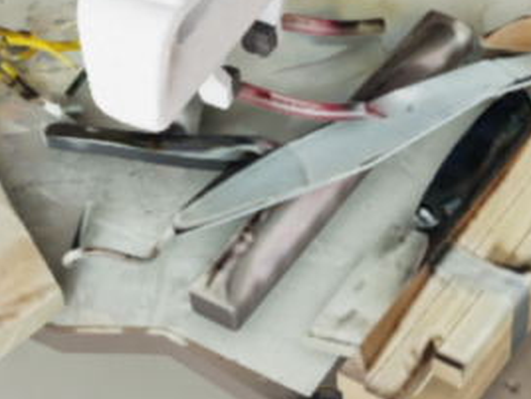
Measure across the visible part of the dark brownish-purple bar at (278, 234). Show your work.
Actual size ≈ 3.3 cm
Edge pixels: (252, 212), (301, 253)
Apparent size = √((301 - 252)² + (253 - 212)²) = 64 px
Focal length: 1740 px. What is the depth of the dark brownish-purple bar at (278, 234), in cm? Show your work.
Distance from the camera = focal length × actual size / apparent size = 1740 × 3.3 / 64 = 89.7 cm
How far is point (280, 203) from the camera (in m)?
0.885
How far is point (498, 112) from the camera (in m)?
0.937
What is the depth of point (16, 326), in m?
0.853
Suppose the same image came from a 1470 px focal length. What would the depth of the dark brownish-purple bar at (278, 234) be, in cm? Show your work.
Distance from the camera = focal length × actual size / apparent size = 1470 × 3.3 / 64 = 75.8 cm
